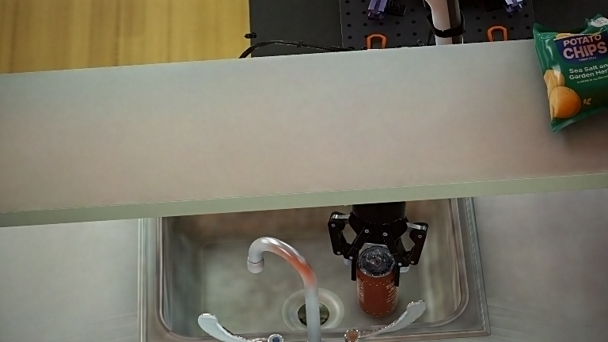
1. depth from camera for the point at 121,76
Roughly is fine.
Approximately 2.4 m.
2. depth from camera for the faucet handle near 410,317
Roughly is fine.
Approximately 2.7 m.
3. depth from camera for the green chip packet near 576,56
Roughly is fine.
Approximately 2.3 m.
